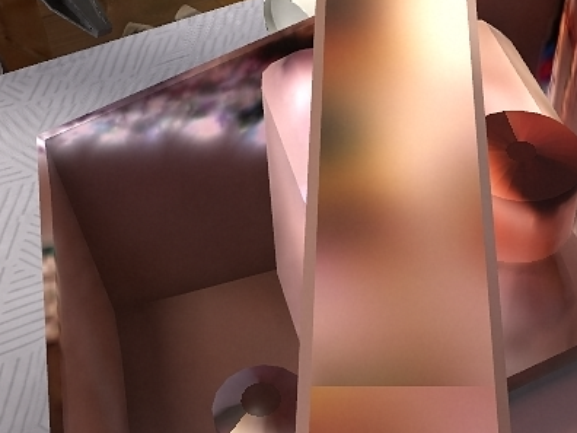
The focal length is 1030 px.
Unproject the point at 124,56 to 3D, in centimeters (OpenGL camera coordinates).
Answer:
(-9.1, 9.0, -58.9)

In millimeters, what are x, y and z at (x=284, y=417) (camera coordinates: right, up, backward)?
(-1, -59, -302)

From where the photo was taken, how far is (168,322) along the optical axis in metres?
0.456

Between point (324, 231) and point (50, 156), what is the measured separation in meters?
0.312

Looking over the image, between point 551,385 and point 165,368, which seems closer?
point 551,385

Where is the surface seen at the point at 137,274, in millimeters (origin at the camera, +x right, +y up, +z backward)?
(-65, -25, -451)

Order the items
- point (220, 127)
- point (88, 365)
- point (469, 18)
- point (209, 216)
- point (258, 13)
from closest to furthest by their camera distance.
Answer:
point (469, 18), point (88, 365), point (220, 127), point (209, 216), point (258, 13)

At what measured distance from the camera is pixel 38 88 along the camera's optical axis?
0.574 metres

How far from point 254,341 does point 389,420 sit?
365 millimetres

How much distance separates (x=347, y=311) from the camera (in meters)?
0.091

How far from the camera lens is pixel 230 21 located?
60.6cm

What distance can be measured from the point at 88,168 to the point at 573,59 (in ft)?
0.626

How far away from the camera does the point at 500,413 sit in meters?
0.084

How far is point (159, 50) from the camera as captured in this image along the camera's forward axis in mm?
591

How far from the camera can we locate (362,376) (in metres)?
0.087

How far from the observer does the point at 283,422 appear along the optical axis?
0.301 meters

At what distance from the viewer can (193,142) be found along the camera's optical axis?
409 mm

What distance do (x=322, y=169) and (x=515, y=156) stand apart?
17.2 centimetres

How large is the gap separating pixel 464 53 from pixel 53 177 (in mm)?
298

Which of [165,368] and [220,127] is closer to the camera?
[220,127]

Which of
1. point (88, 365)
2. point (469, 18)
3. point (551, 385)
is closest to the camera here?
point (469, 18)

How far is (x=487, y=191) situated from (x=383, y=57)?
0.066 feet

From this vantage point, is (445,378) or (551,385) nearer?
(445,378)
